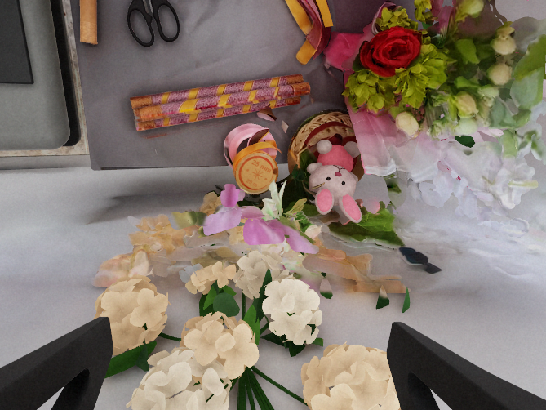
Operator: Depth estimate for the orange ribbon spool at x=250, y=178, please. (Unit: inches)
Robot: 18.4 in
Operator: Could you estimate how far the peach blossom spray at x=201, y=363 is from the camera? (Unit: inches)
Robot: 8.2 in
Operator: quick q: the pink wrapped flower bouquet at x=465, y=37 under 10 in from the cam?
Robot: Nope
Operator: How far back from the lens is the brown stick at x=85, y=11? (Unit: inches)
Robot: 14.8 in
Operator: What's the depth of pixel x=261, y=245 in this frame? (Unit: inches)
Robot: 16.1 in
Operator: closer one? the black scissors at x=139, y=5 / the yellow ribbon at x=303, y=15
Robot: The black scissors
